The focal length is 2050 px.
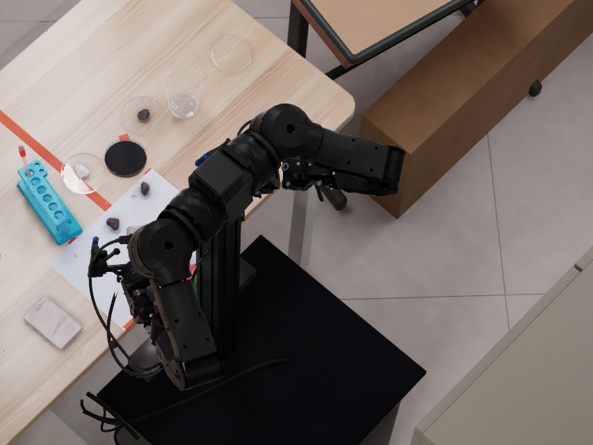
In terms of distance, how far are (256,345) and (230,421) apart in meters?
0.178

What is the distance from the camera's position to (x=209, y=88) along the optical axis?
168.24 inches

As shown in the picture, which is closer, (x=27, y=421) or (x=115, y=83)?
(x=27, y=421)

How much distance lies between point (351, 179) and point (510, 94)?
1344 mm

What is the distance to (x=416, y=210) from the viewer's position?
5.017 m

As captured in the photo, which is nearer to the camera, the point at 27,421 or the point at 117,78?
the point at 27,421

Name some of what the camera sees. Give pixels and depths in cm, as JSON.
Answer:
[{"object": "empty clear petri dish", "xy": [238, 59], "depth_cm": 430.4}, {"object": "blue test tube rack", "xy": [61, 227], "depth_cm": 405.0}, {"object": "clear plastic beaker", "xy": [187, 90], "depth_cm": 425.2}, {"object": "white streak plate", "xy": [40, 316], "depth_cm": 400.7}]

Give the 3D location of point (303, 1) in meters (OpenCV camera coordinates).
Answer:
(0.015, -0.470, 4.367)

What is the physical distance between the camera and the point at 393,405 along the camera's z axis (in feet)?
13.818

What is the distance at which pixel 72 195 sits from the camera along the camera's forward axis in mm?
4142

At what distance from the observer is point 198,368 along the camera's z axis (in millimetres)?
3558

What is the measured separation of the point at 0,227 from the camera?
410.1 centimetres

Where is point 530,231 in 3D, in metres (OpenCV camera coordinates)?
(0.573, 0.023, 5.006)

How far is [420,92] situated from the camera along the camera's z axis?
478.7cm

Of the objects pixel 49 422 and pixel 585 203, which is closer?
pixel 49 422

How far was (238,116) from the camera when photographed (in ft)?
13.931

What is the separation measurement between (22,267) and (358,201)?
3.902 feet

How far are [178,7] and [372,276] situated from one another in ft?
3.034
